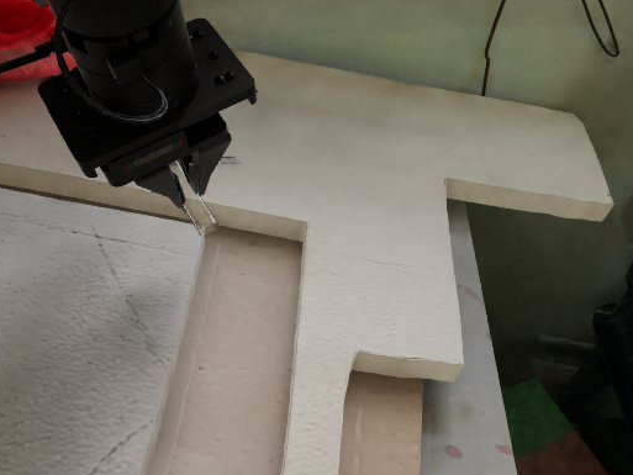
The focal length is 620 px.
In this image, the depth of the large white foam slab seen at (x=323, y=142) is roughly 58 centimeters.
Between the surface at (x=415, y=243) and the surface at (x=110, y=320), the lens is nearest to the surface at (x=110, y=320).
The surface at (x=380, y=332) appears at a camera distance of 44 centimeters.
The camera's distance to the surface at (x=336, y=426) comes out to 38 centimeters.
The actual distance between the large white foam slab seen at (x=323, y=142) and the surface at (x=336, y=426) is close to 29 centimeters.
